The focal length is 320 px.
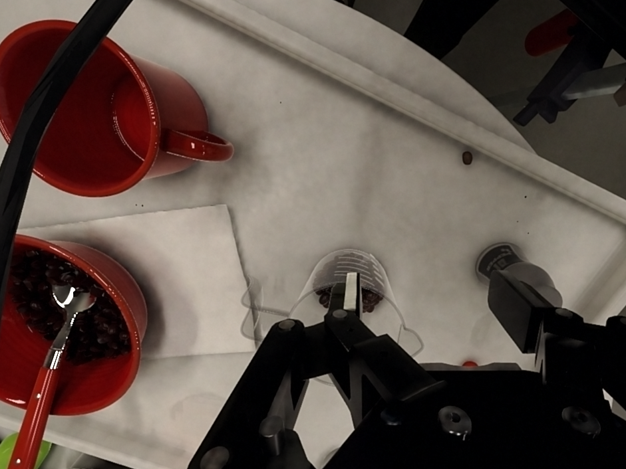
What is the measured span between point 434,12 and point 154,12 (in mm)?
367

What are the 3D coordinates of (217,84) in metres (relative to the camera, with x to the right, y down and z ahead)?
(-0.069, -0.114, 0.252)

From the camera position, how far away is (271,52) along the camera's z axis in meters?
0.237

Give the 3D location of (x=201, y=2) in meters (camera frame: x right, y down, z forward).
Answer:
(-0.069, -0.150, 0.217)

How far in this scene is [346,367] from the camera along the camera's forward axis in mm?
115

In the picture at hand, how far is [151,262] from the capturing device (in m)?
0.304

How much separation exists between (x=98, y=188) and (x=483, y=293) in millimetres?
300

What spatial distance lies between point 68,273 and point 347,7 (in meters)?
0.315

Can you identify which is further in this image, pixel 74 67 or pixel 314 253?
pixel 314 253

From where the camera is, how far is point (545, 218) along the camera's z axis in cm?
24.1

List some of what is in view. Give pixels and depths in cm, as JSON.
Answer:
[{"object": "red handled spoon", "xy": [48, 380], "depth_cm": 29.2}]

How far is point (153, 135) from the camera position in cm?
18.9

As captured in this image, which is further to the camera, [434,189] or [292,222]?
[292,222]

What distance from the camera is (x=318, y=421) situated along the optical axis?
1.119 ft

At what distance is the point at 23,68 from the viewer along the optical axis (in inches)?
7.85

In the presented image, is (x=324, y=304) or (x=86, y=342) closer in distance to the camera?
(x=324, y=304)

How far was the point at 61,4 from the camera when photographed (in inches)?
9.96
